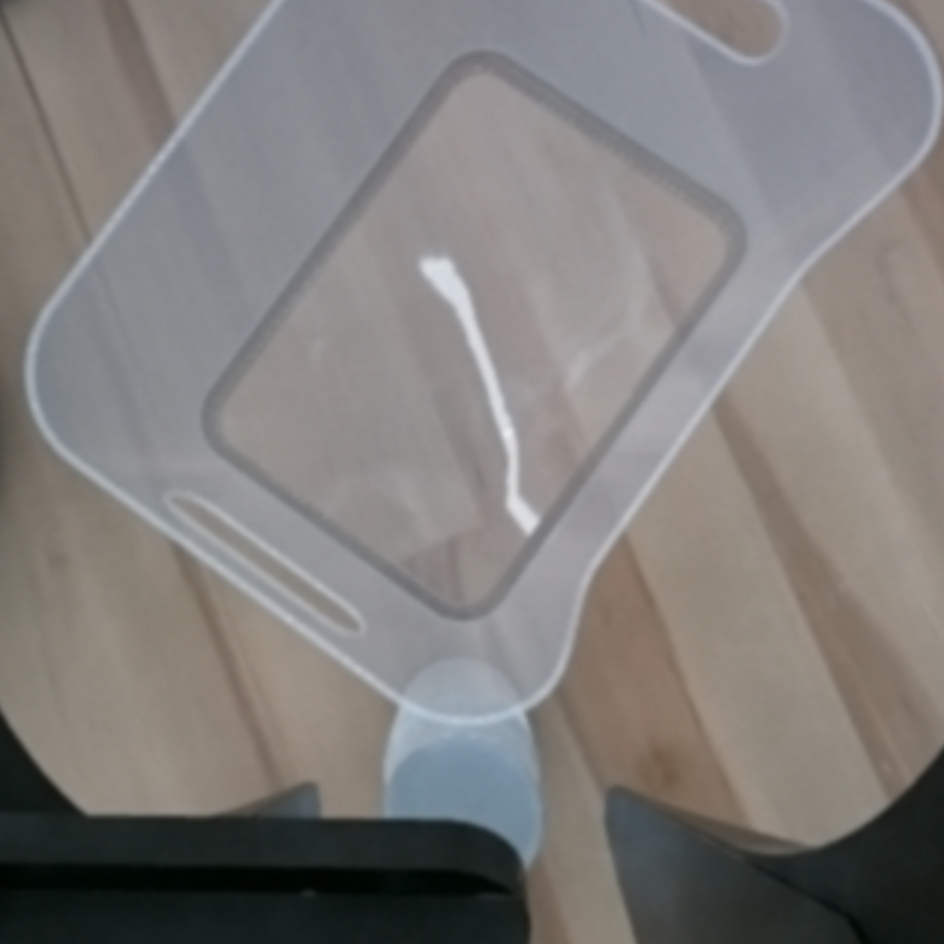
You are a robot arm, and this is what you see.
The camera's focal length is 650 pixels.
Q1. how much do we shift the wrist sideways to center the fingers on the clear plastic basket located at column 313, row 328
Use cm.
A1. The left/right displacement of the clear plastic basket located at column 313, row 328 relative to the tool tip is 5.2cm to the left.

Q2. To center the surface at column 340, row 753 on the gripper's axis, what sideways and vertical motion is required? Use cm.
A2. To center the surface at column 340, row 753 on the tool axis, the gripper moves 4.0cm to the left and 4.9cm down.

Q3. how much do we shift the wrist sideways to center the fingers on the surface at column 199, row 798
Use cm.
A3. The left/right displacement of the surface at column 199, row 798 relative to the tool tip is 8.9cm to the left.

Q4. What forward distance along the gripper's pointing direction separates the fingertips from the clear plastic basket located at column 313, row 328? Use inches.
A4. The axial distance from the jaws to the clear plastic basket located at column 313, row 328 is 4.8in.

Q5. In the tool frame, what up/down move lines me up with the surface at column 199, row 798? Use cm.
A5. In gripper coordinates, the vertical correction needed to align with the surface at column 199, row 798 is 6.3cm down.

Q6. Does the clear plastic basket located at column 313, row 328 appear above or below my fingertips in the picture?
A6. The clear plastic basket located at column 313, row 328 appears above the fingertips in the picture.

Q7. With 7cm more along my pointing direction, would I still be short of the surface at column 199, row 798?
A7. no

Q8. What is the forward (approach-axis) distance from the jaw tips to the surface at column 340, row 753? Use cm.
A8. Ignoring sideways offset, the surface at column 340, row 753 is ahead of the fingertips along the approach axis by 5.7cm.

